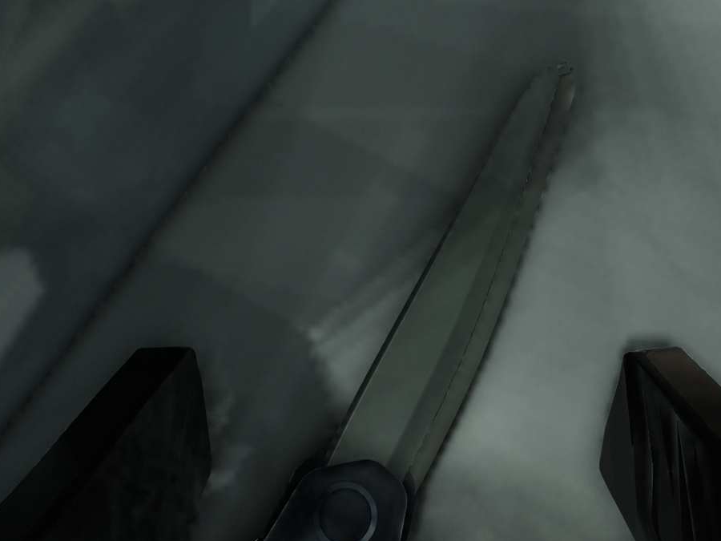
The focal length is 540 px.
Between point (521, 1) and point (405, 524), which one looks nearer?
point (405, 524)

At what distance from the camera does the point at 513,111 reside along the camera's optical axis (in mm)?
106

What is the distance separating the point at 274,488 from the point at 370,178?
0.059m

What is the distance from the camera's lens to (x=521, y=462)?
8.6 centimetres

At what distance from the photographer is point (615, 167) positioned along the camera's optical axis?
0.343 ft

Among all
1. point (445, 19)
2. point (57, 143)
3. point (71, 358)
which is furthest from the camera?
point (445, 19)

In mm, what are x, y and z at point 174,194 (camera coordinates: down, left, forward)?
(-14, 35, 104)

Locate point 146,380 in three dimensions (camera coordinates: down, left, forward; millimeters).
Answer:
(13, 25, 63)

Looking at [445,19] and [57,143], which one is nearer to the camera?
[57,143]

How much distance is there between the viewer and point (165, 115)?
0.301 feet

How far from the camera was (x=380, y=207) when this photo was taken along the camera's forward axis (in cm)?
10.4

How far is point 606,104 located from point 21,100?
0.334 ft

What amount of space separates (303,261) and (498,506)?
0.053 meters

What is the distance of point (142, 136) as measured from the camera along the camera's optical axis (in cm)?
8.9

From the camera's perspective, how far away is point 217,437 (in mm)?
90

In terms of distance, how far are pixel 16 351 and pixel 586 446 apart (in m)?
0.092

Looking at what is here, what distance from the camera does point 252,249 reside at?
10.2 centimetres

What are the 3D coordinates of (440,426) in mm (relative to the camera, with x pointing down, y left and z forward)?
(24, -13, 84)

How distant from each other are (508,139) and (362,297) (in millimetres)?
42

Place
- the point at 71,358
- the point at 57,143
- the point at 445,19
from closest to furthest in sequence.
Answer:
1. the point at 57,143
2. the point at 71,358
3. the point at 445,19

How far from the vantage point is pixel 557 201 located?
4.03 inches

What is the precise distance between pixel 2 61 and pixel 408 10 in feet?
0.277

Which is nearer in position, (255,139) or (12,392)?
(12,392)
